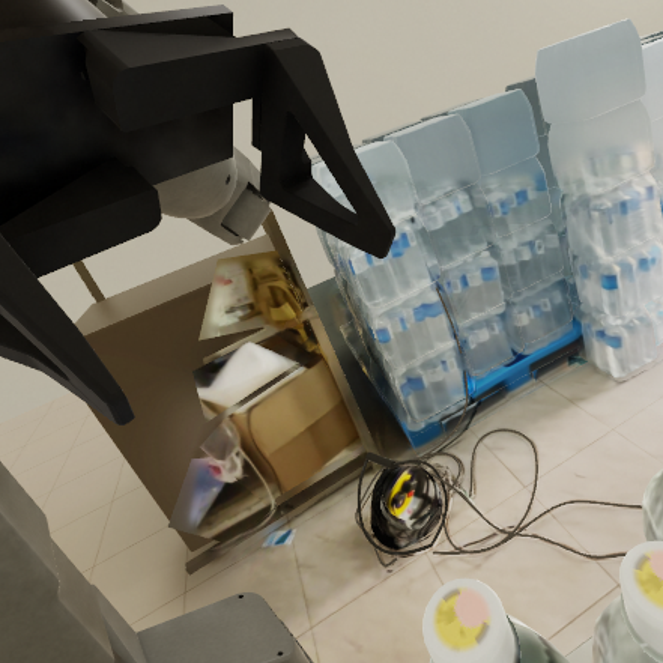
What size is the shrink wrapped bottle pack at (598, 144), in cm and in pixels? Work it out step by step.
Real span ≈ 93.9 cm
Edges: (585, 33), (619, 317)
Span in the image = √((619 - 585)² + (317 - 33)²) = 286 px
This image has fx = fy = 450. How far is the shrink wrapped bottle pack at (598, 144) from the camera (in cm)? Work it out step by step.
Depth = focal length × real span / span in the image = 450 × 93.9 / 286 = 147.7 cm
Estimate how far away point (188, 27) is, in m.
0.15
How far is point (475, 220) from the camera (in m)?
1.61
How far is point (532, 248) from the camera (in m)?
1.73
